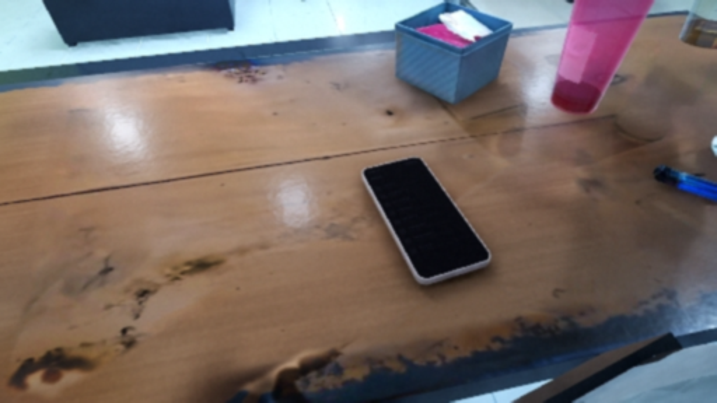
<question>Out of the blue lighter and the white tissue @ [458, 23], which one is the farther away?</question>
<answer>the white tissue</answer>
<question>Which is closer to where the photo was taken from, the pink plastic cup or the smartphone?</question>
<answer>the smartphone</answer>
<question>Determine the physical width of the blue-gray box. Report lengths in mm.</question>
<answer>162 mm</answer>
